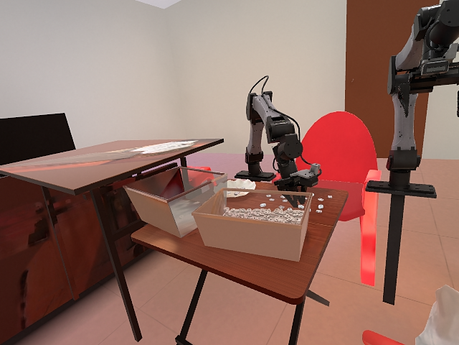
<question>Can u tell how long the translucent plastic bin near (290, 241) is
Answer in meters.</question>
<answer>The object referred to as the translucent plastic bin near (290, 241) is roughly 0.298 m long.</answer>
